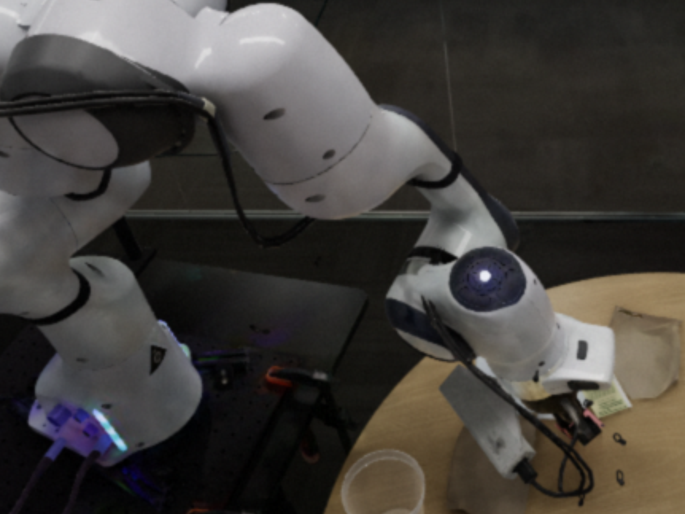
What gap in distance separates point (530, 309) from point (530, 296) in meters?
0.012

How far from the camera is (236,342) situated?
1.162 m

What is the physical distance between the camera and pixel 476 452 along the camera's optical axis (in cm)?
95.5

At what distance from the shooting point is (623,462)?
90.5 cm

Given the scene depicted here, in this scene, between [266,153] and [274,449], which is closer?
[266,153]

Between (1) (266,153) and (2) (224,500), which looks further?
(2) (224,500)

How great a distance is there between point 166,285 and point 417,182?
2.216 ft

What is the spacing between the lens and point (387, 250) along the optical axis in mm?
2351

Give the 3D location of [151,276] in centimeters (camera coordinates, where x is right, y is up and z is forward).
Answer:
(-30.8, -2.8, 130.9)

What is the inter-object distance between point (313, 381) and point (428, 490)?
0.215 metres

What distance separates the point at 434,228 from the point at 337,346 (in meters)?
0.392

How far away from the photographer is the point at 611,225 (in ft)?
7.357

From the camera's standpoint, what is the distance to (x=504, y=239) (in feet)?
2.523

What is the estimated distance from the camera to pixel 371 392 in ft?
6.462

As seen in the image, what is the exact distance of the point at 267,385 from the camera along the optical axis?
107.9 centimetres

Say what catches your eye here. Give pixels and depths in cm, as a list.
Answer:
- clear plastic cup (379, 487): 89.9 cm

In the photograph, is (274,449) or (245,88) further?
(274,449)

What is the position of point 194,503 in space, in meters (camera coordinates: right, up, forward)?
(-0.172, -0.298, 0.969)
